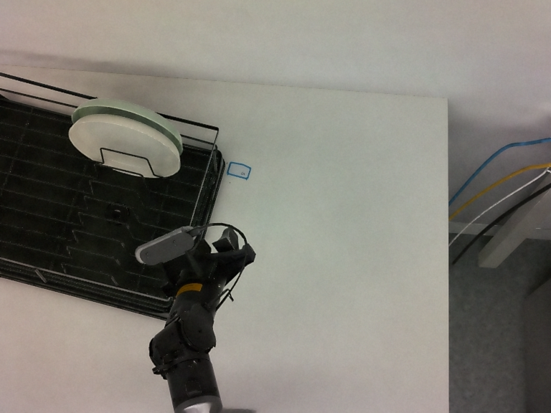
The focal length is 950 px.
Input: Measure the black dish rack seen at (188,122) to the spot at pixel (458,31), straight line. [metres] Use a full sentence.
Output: A straight line from the black dish rack seen at (188,122) to the spot at pixel (458,31) would be 0.45 m long.
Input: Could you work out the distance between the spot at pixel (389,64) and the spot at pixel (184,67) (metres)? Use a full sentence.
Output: As the crow flies, the spot at pixel (389,64) to the spot at pixel (184,67) is 0.35 m.
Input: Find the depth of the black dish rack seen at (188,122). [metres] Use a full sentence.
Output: From the viewpoint of this photo, the black dish rack seen at (188,122) is 1.51 m away.
